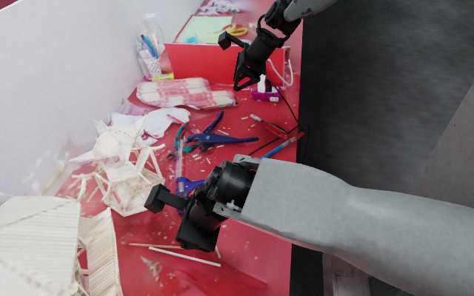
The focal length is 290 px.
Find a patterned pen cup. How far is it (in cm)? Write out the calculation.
Location: (151, 68)
Opposite edges: (137, 58), (159, 54)
Size in pixels = sqrt((159 - 137)^2 + (58 - 54)^2) = 22 px
Real size ≈ 8.6 cm
Depth = focal length * real size / size in pixels = 290 * 8.6 / 22 = 113.4 cm
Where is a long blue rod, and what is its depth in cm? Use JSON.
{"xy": [268, 155], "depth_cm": 79.4}
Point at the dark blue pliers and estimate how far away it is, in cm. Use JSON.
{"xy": [219, 139], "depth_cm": 83.5}
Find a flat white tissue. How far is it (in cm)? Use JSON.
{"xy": [156, 127], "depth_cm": 90.0}
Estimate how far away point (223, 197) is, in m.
0.416
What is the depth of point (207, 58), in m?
1.037
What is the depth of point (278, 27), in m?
0.679
